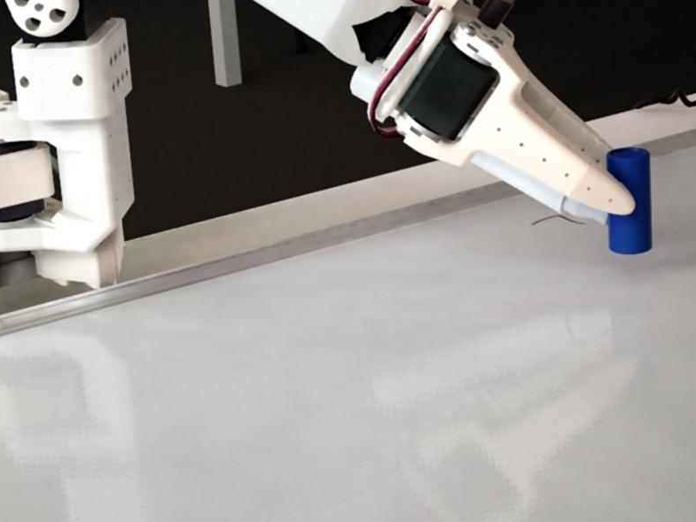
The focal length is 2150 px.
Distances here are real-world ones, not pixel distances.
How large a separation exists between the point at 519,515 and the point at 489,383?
104mm

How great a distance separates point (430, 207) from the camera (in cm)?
90.9

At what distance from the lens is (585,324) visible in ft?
2.52

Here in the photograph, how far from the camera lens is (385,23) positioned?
79.8 centimetres

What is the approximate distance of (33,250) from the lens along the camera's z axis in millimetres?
865

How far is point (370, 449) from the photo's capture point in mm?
678

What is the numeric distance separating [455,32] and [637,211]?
96mm

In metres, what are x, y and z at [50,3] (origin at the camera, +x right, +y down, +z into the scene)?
(-0.109, -0.094, 0.788)

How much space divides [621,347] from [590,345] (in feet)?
0.04

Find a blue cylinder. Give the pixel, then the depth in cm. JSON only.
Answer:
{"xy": [628, 159], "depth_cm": 79.3}

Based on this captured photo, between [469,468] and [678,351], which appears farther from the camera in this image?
[678,351]

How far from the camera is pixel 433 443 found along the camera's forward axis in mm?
679

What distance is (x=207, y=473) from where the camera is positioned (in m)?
0.67

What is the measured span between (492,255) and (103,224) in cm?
15.3

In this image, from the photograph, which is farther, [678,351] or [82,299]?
[82,299]

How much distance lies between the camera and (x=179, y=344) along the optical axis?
78.0 cm

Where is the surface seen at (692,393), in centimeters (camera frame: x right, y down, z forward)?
(11.3, 4.4, 70.2)

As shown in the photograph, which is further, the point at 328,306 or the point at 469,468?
the point at 328,306
